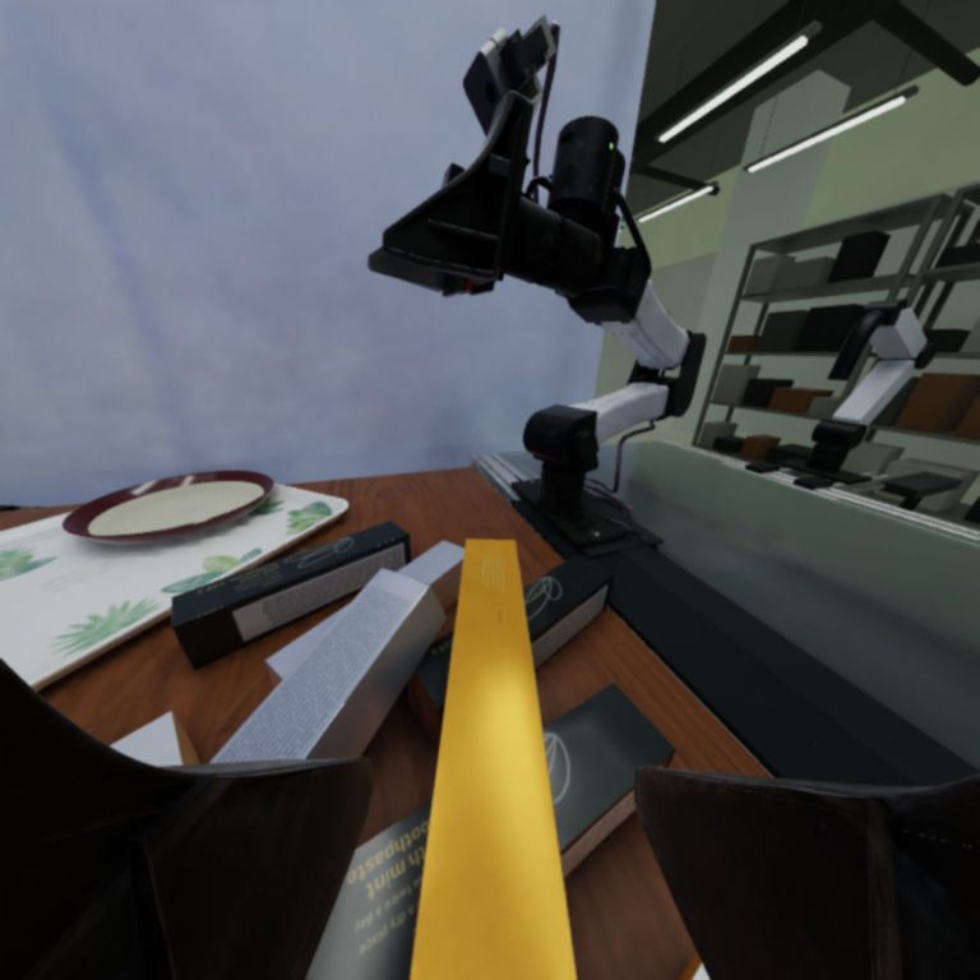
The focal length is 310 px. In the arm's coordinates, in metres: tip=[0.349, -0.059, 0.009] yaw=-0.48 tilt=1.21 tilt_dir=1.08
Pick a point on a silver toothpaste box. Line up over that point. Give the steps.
Silver toothpaste box: at (324, 724)
Going straight down, the gripper lands at: (492, 800)
Offset right in the picture ≈ -0.073 m
Offset up in the picture ≈ 0.034 m
Picture right, in the arm's axes = (cos(yaw), sin(yaw)) = (cos(-0.48), sin(-0.48)) = (0.887, -0.462)
Picture up, in the arm's axes = (-sin(yaw), cos(yaw)) = (0.462, 0.887)
Move = offset right × picture right + offset up × picture up = -0.073 × (0.887, -0.462) + 0.034 × (0.462, 0.887) = (-0.049, 0.064) m
Goal = tip + move = (0.349, -0.059) + (-0.049, 0.064) = (0.300, 0.005) m
Distance to move = √((-0.049)² + 0.064²) = 0.081 m
Already lined up (within 0.02 m)? 0.081 ≥ 0.02, so no
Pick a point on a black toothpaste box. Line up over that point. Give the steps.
Black toothpaste box: at (299, 585)
Going straight down, the gripper lands at: (492, 800)
Offset right in the picture ≈ -0.159 m
Offset up in the picture ≈ 0.158 m
Picture right, in the arm's axes = (cos(yaw), sin(yaw)) = (cos(-0.48), sin(-0.48)) = (0.887, -0.462)
Picture up, in the arm's axes = (-sin(yaw), cos(yaw)) = (0.462, 0.887)
Move = offset right × picture right + offset up × picture up = -0.159 × (0.887, -0.462) + 0.158 × (0.462, 0.887) = (-0.068, 0.214) m
Goal = tip + move = (0.349, -0.059) + (-0.068, 0.214) = (0.281, 0.155) m
Distance to move = √((-0.068)² + 0.214²) = 0.225 m
Already lined up (within 0.02 m)? 0.225 ≥ 0.02, so no
